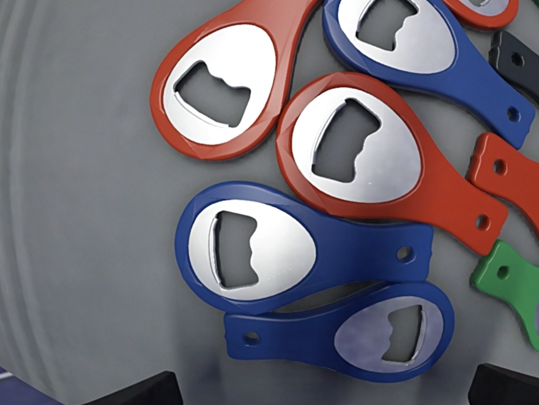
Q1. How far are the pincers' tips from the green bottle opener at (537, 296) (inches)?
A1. 4 in

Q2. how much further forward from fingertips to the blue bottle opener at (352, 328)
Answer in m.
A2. 0.04 m

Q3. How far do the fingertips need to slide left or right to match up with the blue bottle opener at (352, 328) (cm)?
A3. Right by 1 cm

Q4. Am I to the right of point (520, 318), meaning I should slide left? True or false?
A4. False

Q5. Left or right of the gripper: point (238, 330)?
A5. Left

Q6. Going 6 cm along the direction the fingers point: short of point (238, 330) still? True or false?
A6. False

